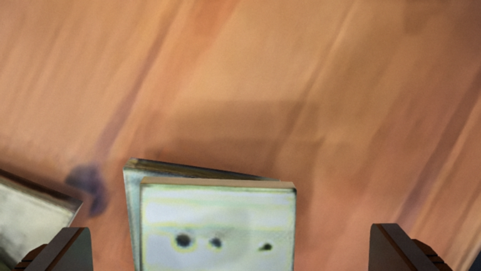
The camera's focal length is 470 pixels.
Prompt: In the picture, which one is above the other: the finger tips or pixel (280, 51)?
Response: pixel (280, 51)

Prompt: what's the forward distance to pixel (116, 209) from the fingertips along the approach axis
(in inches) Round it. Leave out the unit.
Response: 3

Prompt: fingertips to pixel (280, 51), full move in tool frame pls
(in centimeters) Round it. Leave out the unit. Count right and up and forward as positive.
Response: (+2, +6, +8)

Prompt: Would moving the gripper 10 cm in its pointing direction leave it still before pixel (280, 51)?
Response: no

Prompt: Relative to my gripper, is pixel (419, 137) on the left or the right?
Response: right

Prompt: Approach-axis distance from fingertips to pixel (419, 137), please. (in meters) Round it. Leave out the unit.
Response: 0.08

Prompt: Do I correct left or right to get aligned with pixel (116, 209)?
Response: left

